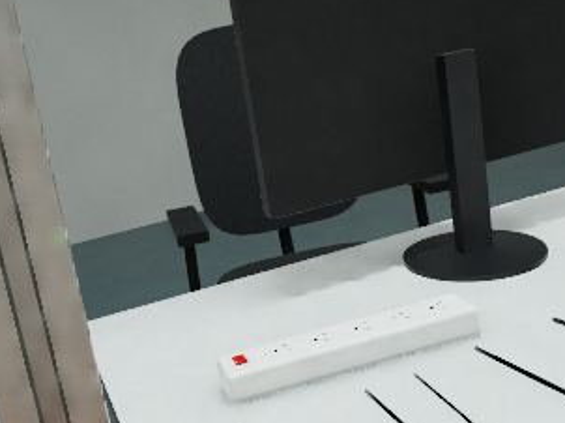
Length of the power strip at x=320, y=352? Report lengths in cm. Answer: 30.4 cm
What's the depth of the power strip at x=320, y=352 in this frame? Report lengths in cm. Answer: 78.0 cm
